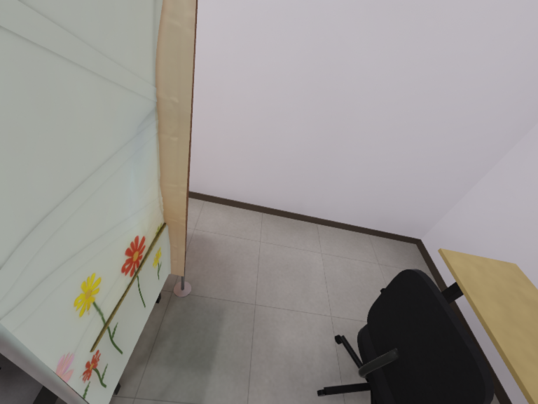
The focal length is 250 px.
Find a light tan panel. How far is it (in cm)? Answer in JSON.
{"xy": [171, 47], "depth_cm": 75.3}
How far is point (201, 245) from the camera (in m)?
2.104
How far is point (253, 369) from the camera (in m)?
1.531
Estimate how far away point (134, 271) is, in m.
1.017
